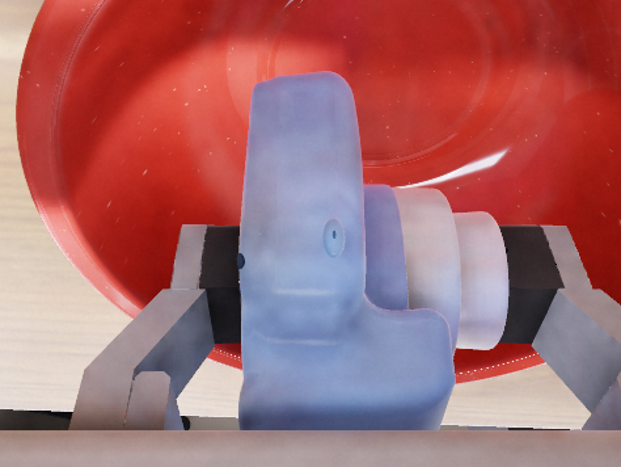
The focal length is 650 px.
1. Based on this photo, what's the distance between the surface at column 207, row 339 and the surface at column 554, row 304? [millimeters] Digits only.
64
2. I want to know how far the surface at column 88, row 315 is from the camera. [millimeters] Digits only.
276
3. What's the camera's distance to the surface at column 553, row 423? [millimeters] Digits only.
338
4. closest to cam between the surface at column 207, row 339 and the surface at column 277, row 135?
surface at column 277, row 135
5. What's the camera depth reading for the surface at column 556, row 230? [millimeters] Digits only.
125
